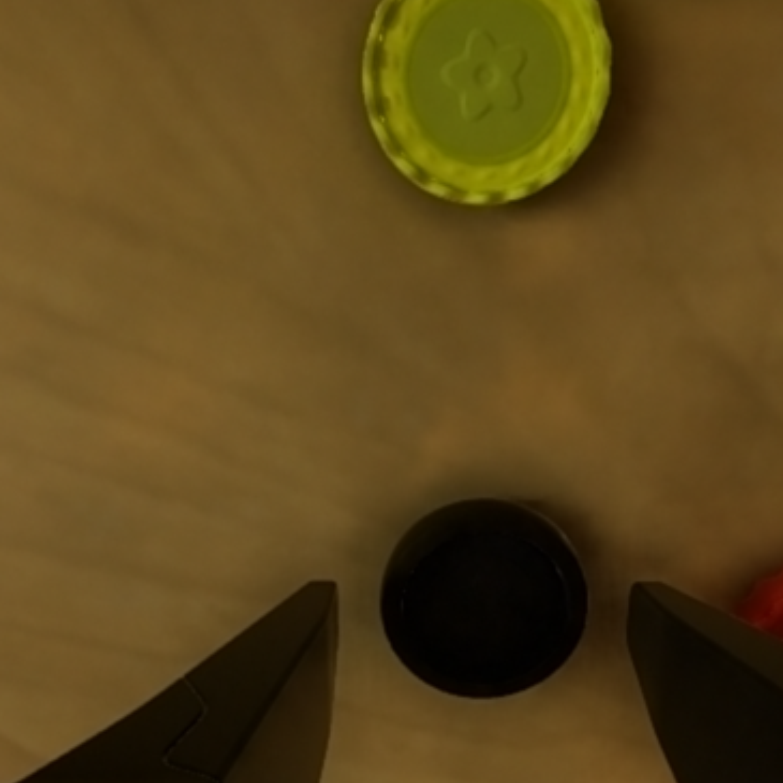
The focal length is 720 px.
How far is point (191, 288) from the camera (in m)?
0.105
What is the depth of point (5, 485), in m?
0.112
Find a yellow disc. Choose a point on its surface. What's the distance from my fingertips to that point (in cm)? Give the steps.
Where the fingertips would meet: at (483, 616), depth ~ 10.8 cm
Yellow disc: at (507, 101), depth ~ 9.4 cm
Forward = object depth - fingertip depth = 9.4 - 10.8 = -1.4 cm
Right of the fingertips ~ 0.2 cm
Down from the fingertips ~ -7.1 cm
Straight-line distance = sqrt(forward**2 + right**2 + down**2) = sqrt((-1.4)**2 + 0.2**2 + (-7.1)**2) = 7.2 cm
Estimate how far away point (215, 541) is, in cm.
11.5
